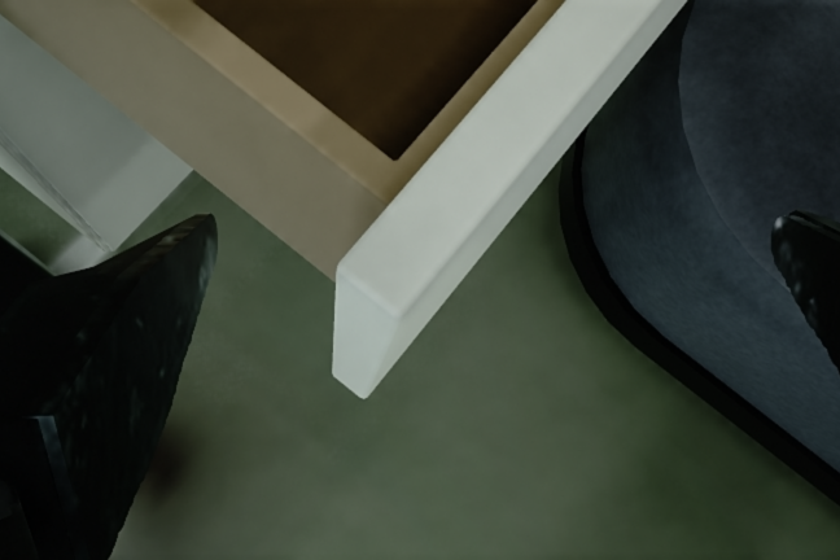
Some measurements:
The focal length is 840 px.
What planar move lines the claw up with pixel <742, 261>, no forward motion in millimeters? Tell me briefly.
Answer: 175 millimeters right and 165 millimeters down should do it.
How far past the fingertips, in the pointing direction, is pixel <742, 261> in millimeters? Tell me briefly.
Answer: Roughly 309 millimeters ahead of the tips.
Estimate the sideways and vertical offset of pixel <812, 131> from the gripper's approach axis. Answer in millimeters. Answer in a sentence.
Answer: It's 216 millimeters right and 96 millimeters down in the gripper's frame.
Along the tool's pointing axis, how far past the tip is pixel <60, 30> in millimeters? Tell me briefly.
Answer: Roughly 160 millimeters.
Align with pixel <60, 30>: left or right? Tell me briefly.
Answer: left
